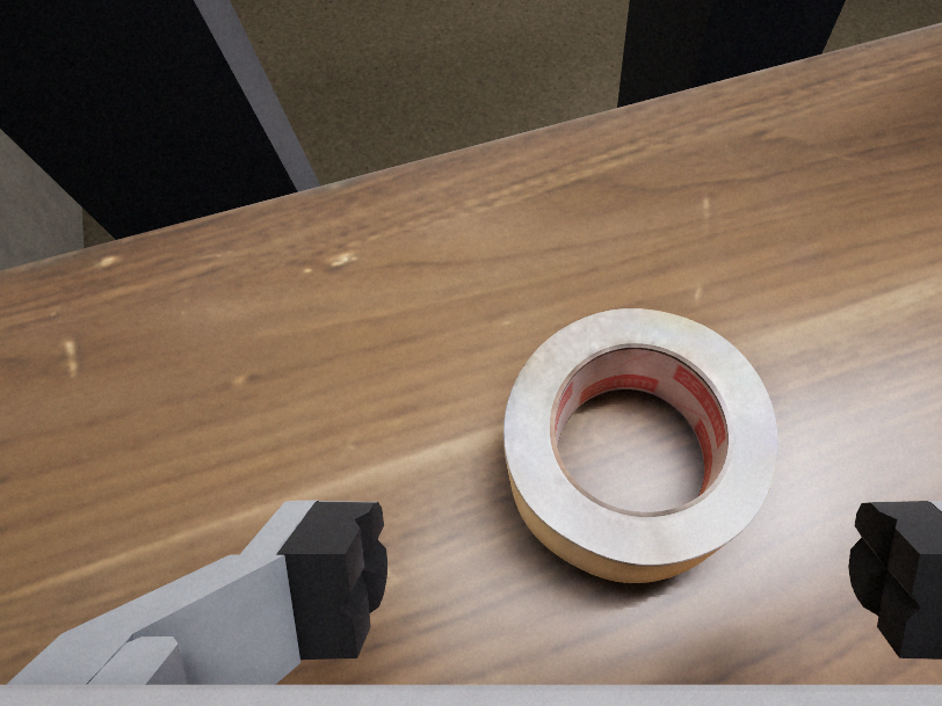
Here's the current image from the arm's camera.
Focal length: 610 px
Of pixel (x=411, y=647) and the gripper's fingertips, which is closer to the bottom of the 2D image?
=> Pixel (x=411, y=647) is nearer the bottom of the 2D image than the gripper's fingertips.
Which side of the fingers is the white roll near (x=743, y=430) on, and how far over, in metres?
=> Looks like 0.035m right.
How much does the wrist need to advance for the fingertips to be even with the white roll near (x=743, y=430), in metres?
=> Looks like 0.046m.
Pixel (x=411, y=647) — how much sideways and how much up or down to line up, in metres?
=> Shift 0.047m left and 0.054m down.
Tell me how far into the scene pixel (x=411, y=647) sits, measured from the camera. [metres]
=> Maybe 0.153m.
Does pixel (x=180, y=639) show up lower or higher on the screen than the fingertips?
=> In the picture, pixel (x=180, y=639) appears lower than the fingertips.
